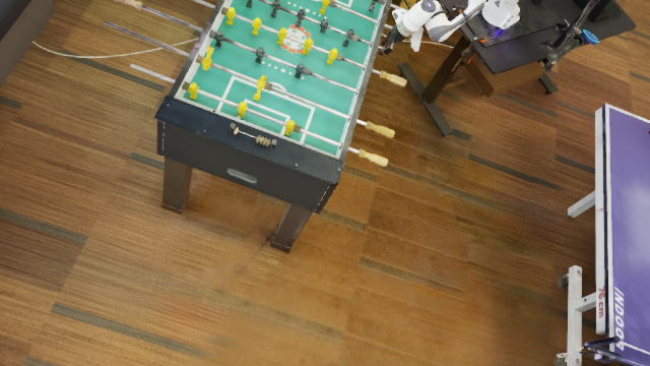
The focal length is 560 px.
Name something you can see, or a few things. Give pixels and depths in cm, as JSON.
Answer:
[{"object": "foosball rod", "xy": [241, 114], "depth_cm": 230.8}]

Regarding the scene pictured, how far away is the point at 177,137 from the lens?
221.7cm

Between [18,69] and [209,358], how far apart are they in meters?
1.835

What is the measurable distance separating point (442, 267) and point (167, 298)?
147.0 cm

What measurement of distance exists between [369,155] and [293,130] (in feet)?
1.072

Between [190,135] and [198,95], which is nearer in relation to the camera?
[190,135]

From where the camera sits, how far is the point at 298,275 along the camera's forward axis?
9.470 ft

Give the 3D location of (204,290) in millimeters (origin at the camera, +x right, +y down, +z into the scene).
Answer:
(-581, 517, 2727)

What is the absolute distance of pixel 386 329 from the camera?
9.431ft

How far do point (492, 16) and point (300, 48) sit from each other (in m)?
1.069

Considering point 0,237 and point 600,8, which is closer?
point 0,237

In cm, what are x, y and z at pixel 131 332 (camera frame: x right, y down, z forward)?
(-87.4, 67.7, 255.3)

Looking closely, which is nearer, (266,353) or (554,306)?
(266,353)

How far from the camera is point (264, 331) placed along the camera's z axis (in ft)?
8.891

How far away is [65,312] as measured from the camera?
2520 mm

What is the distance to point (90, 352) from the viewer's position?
97.38 inches

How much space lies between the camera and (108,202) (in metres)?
2.801

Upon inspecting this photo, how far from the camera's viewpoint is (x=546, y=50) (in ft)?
9.997
